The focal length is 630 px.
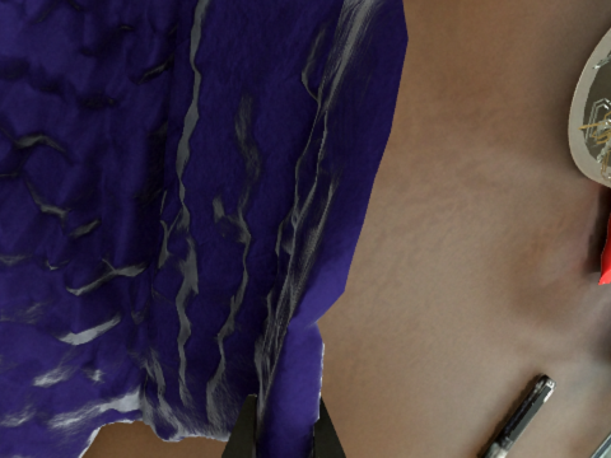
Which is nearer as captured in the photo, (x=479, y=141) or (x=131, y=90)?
(x=131, y=90)

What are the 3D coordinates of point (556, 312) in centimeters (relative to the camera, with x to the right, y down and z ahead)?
(14.5, 4.8, 36.7)

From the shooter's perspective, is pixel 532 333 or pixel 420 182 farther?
pixel 532 333

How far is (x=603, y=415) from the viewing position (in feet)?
1.48

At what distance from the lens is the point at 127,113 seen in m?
0.19

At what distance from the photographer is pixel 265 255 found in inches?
6.98

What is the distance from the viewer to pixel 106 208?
0.20 metres

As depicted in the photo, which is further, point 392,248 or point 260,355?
point 392,248

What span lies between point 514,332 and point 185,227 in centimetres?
22.6

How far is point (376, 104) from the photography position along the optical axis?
118 mm

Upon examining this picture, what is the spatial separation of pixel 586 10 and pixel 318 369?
0.789 ft

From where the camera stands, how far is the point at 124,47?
0.18 m

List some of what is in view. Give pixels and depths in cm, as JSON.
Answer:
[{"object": "black pen", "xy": [511, 433], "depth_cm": 37.9}]

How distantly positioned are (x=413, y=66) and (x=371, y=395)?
0.16 metres

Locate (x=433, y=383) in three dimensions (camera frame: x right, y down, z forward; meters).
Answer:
(0.068, 0.082, 0.336)

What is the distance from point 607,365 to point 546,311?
100 millimetres

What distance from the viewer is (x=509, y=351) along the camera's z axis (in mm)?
360

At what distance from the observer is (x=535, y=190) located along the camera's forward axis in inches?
12.29
